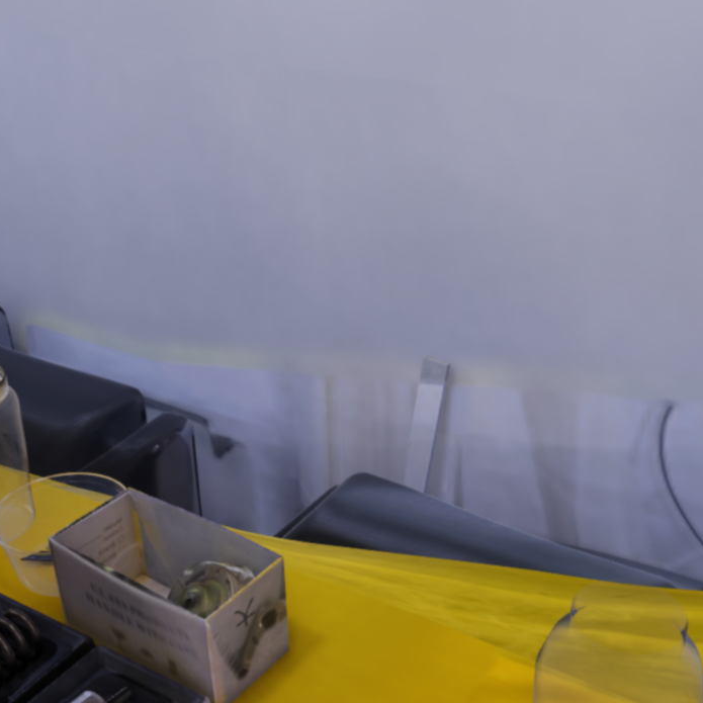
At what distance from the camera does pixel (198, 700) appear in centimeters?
84.1 cm.
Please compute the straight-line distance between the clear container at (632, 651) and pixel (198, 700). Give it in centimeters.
34.5 cm.
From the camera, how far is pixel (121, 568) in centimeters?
100.9 cm.
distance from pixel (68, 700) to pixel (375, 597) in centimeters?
31.1 cm.
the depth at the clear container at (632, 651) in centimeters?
80.4 cm.
